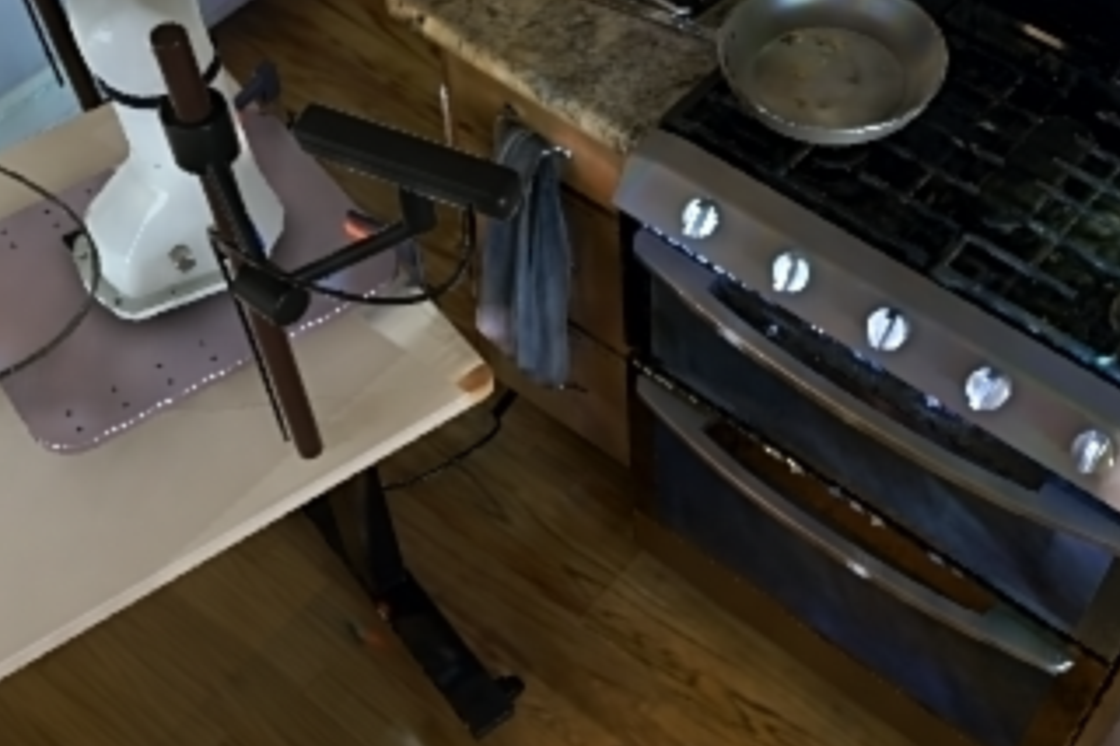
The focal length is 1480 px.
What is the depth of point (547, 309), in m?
2.097
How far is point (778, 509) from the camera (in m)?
1.894
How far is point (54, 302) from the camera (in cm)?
157.9
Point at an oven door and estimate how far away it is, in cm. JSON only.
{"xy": [729, 513], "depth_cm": 212.0}
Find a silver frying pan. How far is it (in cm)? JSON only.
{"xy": [876, 36], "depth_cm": 180.9}
